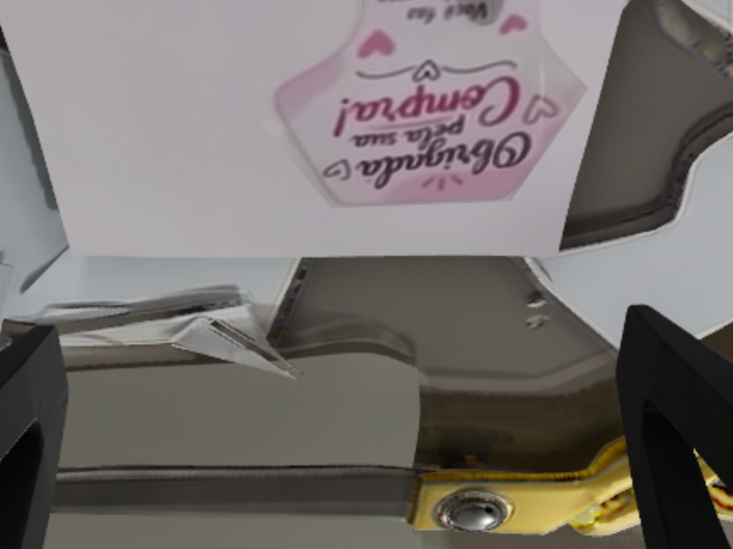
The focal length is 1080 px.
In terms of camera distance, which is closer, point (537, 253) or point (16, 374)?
point (16, 374)

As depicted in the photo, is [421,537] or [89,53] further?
[421,537]

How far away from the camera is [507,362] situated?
0.228 meters

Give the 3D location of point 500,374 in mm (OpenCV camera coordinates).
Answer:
(28, 21, 231)

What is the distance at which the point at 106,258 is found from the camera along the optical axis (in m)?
0.199

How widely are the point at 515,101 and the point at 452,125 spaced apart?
0.034 ft

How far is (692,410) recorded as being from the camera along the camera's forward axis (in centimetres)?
13.4

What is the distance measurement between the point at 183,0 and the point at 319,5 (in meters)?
0.019

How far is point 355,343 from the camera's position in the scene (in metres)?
0.222

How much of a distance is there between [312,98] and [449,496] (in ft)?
0.369

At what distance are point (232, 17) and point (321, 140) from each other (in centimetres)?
2.8

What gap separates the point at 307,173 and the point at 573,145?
44 millimetres

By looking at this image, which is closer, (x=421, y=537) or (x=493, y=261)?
(x=493, y=261)

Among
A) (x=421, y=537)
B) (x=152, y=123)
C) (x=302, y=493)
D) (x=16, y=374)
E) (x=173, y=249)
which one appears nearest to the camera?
(x=16, y=374)

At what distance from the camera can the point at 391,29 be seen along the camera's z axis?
15.3cm

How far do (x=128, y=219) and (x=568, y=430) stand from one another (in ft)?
0.382

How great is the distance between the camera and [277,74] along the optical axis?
0.515 feet

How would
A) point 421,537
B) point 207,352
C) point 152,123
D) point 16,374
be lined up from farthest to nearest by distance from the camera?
1. point 421,537
2. point 207,352
3. point 152,123
4. point 16,374

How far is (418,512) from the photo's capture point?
245 mm

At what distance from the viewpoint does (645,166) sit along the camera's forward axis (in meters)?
0.189

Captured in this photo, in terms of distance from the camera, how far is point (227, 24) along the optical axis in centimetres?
14.9

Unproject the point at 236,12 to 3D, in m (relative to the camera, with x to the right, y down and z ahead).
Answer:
(-0.018, -0.036, 0.147)

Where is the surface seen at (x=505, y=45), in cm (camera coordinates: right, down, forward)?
(2.0, -3.4, 15.8)
